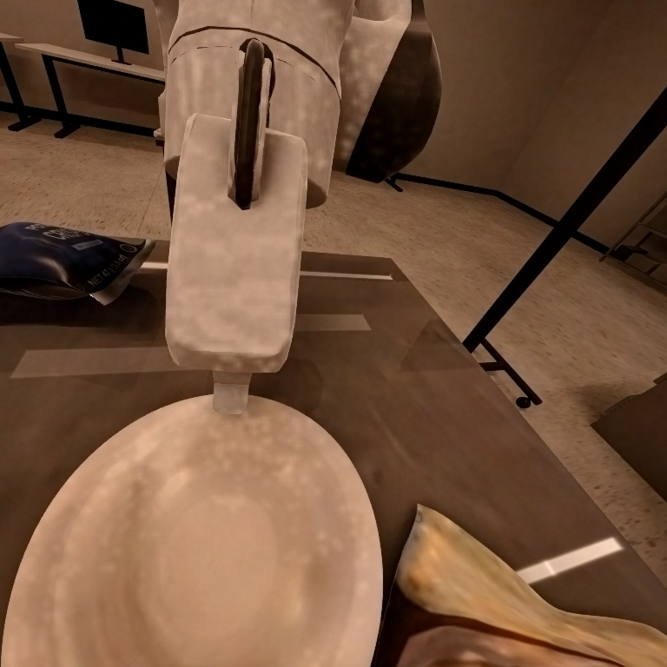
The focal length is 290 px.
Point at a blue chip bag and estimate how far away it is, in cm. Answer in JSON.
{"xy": [114, 261], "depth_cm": 25.4}
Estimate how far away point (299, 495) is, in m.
0.175
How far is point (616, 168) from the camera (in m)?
0.881
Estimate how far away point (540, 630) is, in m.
0.135
